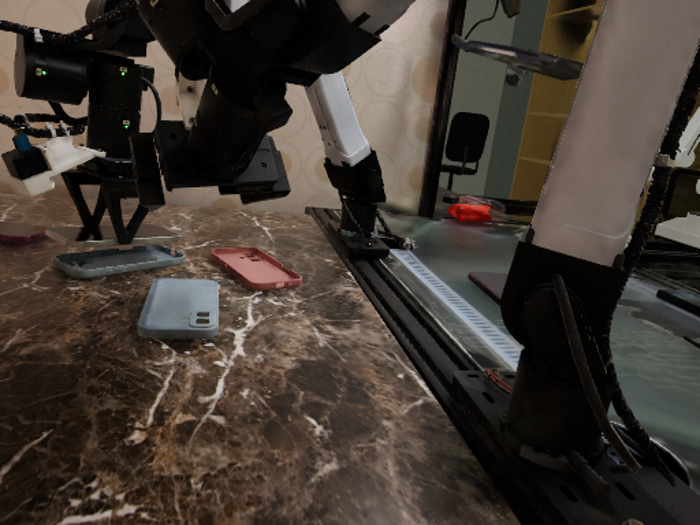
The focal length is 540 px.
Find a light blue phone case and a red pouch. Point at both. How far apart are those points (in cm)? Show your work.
Light blue phone case: pixel (100, 264), depth ≈ 67.8 cm
Red pouch: pixel (469, 215), depth ≈ 125.9 cm
Difference in the image plane ≈ 60.4 cm
Depth difference = 125.9 - 67.8 = 58.1 cm
Straight-line distance = √(difference in the image plane² + depth difference²) = √(60.4² + 58.1²) = 83.8 cm
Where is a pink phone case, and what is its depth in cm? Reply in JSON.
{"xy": [235, 263], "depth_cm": 75.0}
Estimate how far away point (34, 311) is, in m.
0.533
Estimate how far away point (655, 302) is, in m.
0.798
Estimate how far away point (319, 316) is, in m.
0.607
